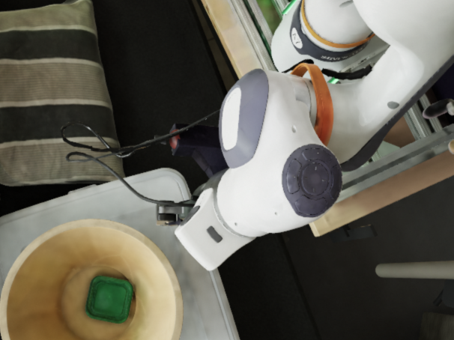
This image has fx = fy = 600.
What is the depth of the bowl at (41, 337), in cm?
101.5
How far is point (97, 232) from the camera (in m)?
1.068
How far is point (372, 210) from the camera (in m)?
1.058
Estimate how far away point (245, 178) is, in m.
0.626
